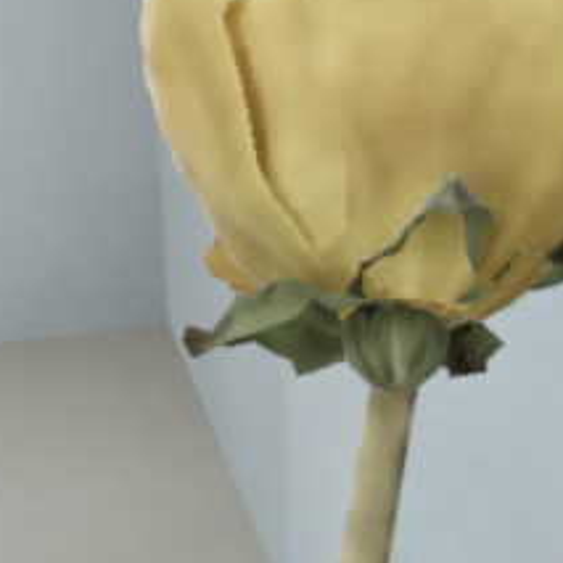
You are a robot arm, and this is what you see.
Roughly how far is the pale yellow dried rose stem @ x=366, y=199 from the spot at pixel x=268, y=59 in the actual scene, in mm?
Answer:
11 mm
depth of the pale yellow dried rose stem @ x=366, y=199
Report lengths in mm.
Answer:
81 mm
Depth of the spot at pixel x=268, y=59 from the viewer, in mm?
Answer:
83 mm
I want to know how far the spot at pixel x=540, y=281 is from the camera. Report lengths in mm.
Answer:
90 mm
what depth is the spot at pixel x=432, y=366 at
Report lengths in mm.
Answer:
86 mm
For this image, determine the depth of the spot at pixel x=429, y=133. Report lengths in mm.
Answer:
80 mm
